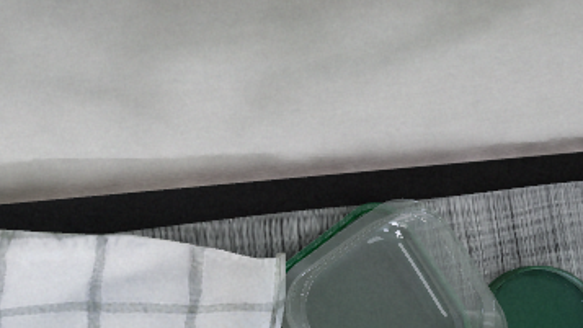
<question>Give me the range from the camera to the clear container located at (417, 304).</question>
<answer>314mm.</answer>
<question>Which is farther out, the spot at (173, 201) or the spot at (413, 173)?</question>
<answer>The spot at (413, 173).</answer>
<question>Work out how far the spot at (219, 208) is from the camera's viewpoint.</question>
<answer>296mm.</answer>
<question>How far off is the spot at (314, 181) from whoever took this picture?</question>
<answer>317mm.</answer>
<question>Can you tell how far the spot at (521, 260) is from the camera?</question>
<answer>352mm.</answer>
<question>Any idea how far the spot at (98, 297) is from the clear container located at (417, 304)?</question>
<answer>156mm.</answer>
